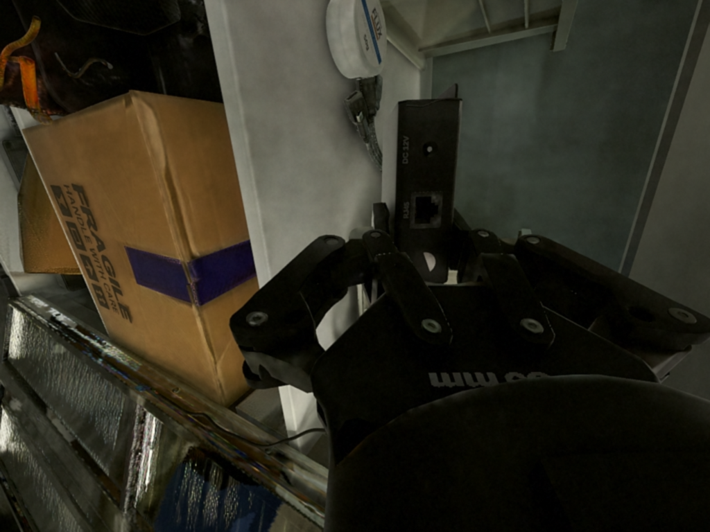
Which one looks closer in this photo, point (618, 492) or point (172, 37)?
point (618, 492)

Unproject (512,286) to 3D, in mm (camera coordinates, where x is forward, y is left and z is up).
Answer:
(84, -47, -6)

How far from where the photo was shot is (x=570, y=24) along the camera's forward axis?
286mm

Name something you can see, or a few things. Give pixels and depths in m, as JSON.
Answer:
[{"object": "white round tub", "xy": [353, 45], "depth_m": 0.228}]

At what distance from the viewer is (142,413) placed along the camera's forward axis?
361 millimetres

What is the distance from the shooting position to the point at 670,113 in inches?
13.58

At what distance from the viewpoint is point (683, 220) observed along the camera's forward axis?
0.30m

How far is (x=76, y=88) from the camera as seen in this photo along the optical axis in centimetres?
31.5

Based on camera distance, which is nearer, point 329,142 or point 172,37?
point 329,142

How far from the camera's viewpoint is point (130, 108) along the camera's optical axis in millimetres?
232

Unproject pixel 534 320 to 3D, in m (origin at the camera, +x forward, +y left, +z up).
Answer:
(0.072, -0.046, -0.014)

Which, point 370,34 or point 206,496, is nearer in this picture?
point 370,34

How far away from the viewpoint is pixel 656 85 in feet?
1.15

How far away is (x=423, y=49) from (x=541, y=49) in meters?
0.17

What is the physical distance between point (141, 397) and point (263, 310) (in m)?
0.39

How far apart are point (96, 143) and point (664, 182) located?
65.4 centimetres

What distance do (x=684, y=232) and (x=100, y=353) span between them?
30.85 inches

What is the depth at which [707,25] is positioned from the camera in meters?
0.31
